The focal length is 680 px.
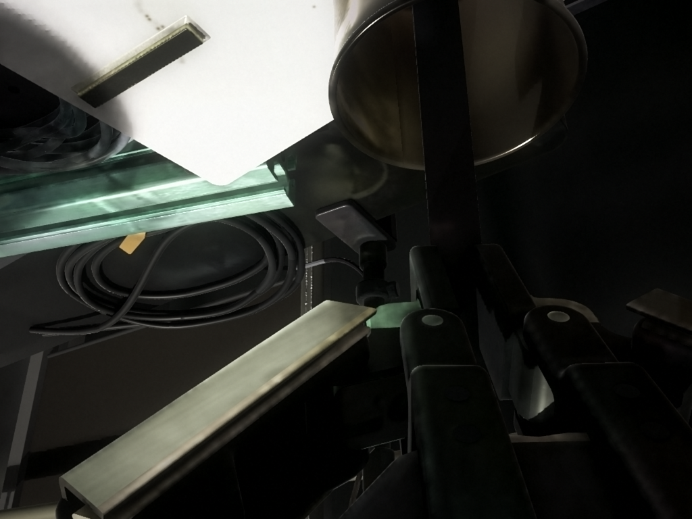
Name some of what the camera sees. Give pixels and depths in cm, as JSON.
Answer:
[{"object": "black cable coil", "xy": [131, 320], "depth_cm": 58.5}]

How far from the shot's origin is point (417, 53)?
0.18 metres

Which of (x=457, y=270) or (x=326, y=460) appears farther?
(x=457, y=270)

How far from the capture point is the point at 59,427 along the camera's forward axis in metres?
1.79

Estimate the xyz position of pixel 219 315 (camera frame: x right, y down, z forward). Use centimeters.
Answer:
(-11.0, 4.9, 58.8)

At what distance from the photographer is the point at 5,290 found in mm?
554

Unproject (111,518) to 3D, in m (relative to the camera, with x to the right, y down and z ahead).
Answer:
(-0.027, 0.030, 0.078)

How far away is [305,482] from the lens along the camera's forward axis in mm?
119

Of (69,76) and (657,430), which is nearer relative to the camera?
(657,430)

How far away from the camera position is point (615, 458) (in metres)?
0.09

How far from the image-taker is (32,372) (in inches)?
75.61

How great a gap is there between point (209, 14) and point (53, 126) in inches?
5.47

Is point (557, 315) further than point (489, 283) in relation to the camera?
No

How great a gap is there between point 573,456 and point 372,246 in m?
0.38

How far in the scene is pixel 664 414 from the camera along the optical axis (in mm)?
91

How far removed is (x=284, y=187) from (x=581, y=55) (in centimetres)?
19.9

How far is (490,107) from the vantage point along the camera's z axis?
0.21 meters

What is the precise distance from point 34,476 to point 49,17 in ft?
5.93
